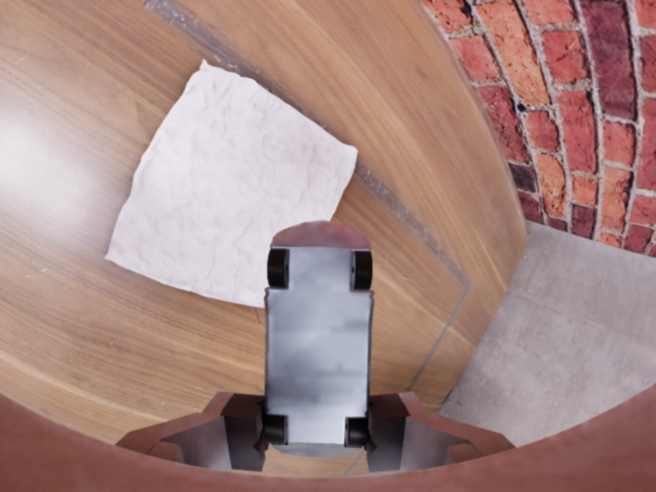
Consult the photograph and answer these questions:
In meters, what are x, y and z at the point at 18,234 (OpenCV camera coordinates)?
(-0.257, -0.010, 0.158)

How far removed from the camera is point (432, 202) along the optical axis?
423 mm

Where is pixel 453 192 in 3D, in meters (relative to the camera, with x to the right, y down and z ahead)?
(0.200, -0.085, 0.449)

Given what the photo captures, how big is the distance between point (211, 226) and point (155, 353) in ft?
0.46

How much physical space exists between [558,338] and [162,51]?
2.834 feet

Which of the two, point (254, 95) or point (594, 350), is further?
point (594, 350)

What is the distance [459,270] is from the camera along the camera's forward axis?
0.52 m

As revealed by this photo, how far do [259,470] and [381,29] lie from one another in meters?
0.41

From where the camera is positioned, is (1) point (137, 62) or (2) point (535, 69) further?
(2) point (535, 69)

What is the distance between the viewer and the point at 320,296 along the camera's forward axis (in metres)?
0.07

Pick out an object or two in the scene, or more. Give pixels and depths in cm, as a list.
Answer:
- white tissue (226, 168): 25.1 cm

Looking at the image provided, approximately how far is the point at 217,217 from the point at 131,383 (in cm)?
19.6

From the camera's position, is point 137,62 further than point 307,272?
Yes

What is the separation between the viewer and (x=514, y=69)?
1.087 ft

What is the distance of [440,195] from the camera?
1.411 ft

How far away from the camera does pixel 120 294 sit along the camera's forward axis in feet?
0.74

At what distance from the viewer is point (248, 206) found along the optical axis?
0.27 metres

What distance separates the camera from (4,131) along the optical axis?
0.427 feet
